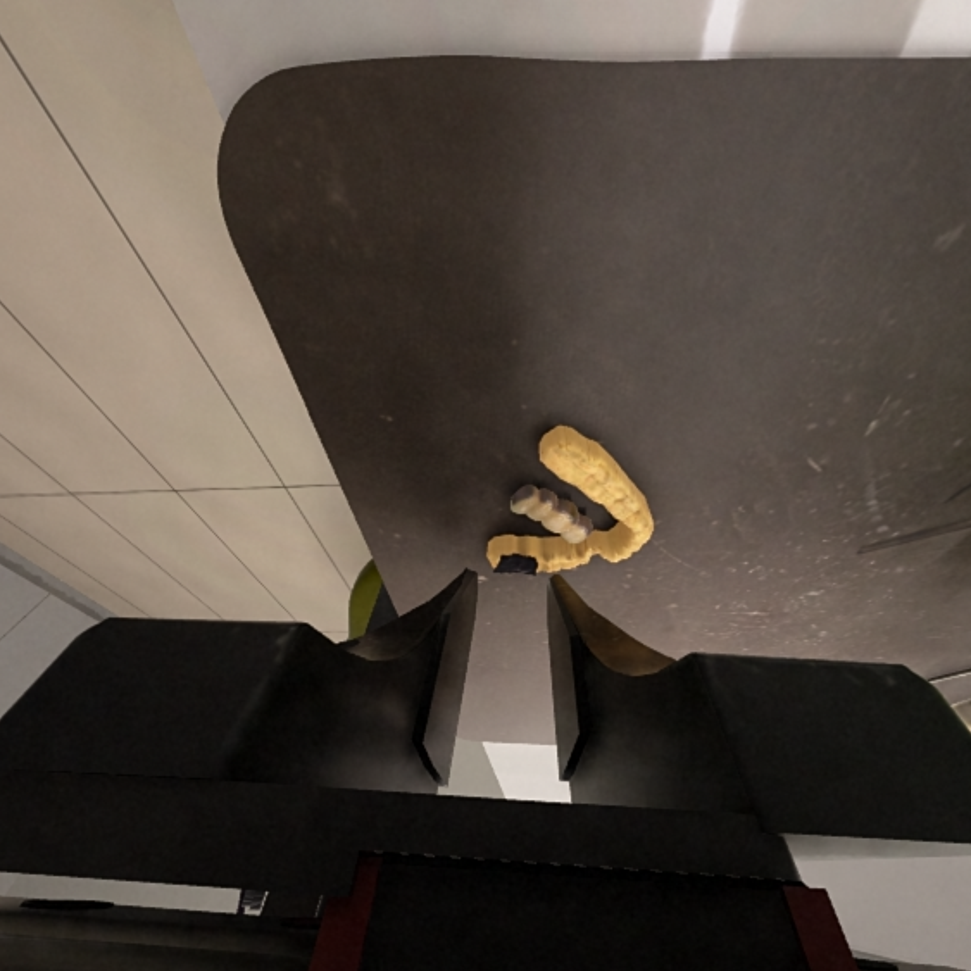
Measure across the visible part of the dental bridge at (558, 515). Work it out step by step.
True size: about 3.5 cm
Edge pixels: (515, 492), (591, 534)
Size in pixels = sqrt((591 - 515)^2 + (534 - 492)^2) = 87 px
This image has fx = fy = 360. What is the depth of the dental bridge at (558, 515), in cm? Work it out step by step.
Depth = focal length * true size / size in pixels = 360 * 3.5 / 87 = 14.5 cm
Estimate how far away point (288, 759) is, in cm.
3.3
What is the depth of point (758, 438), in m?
0.117
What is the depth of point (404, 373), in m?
0.108
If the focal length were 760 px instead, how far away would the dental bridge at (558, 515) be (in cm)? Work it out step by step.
Depth = focal length * true size / size in pixels = 760 * 3.5 / 87 = 30.6 cm
